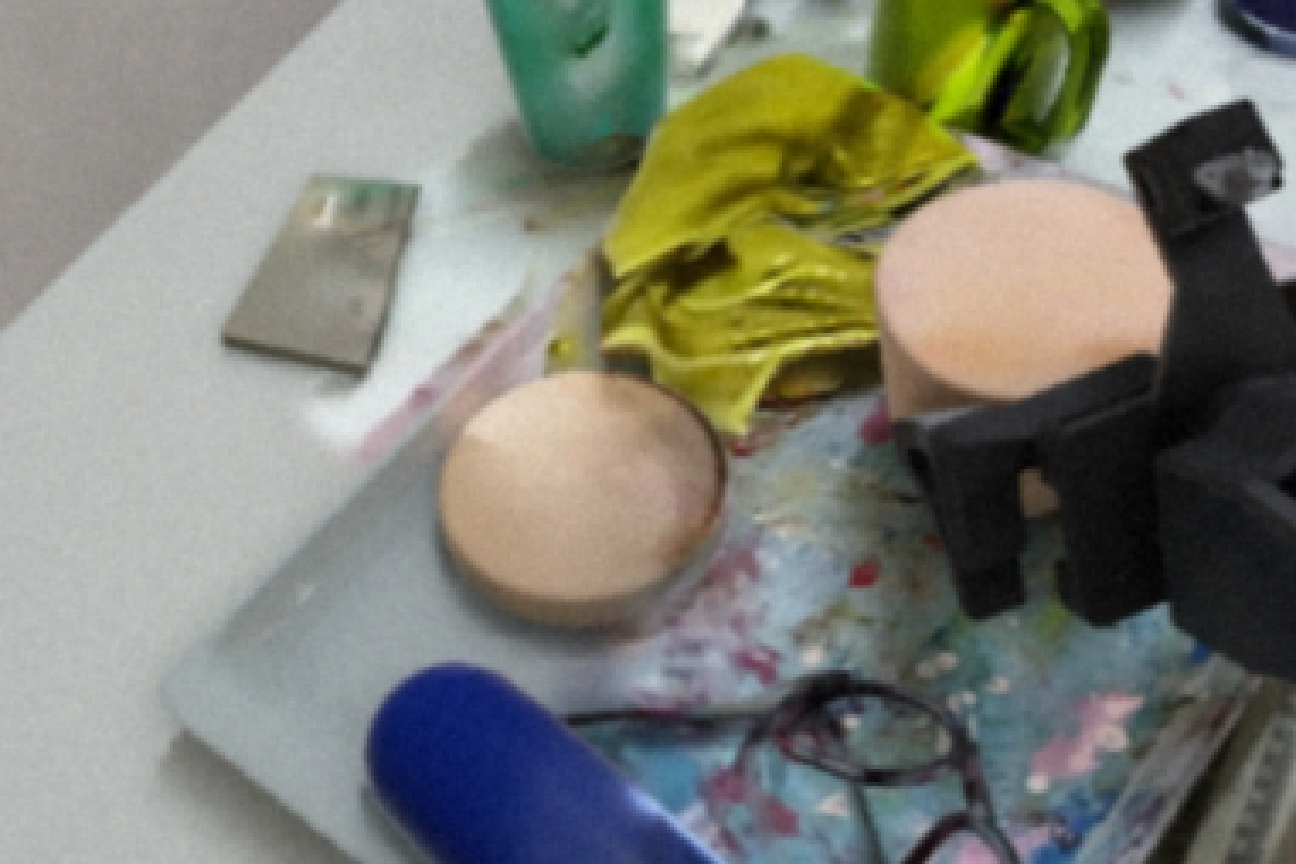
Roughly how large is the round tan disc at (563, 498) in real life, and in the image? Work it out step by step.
Real size ≈ 10.8 cm
Edges: (439, 498), (731, 498)
Size in the image = 731 − 439 = 292 px
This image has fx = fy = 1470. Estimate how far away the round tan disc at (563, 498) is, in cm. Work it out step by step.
Distance from the camera = focal length × real size / size in the image = 1470 × 10.8 / 292 = 54.4 cm
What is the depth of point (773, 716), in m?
0.51
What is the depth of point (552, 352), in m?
0.60
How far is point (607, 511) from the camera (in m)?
0.54
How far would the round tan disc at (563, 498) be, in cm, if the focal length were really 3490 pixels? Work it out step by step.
Distance from the camera = focal length × real size / size in the image = 3490 × 10.8 / 292 = 129.1 cm
